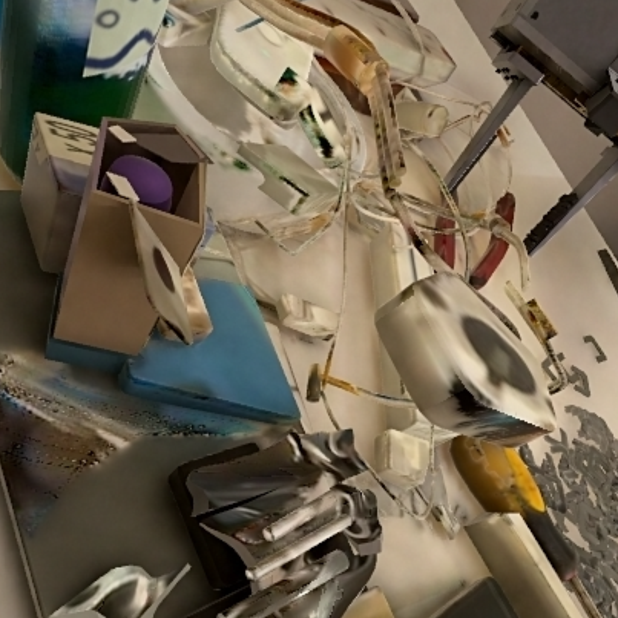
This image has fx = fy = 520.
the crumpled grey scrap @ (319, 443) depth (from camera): 21.7cm.
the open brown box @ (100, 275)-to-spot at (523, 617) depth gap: 9.9cm.
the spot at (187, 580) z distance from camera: 17.4cm.
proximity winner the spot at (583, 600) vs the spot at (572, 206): The spot at (583, 600).
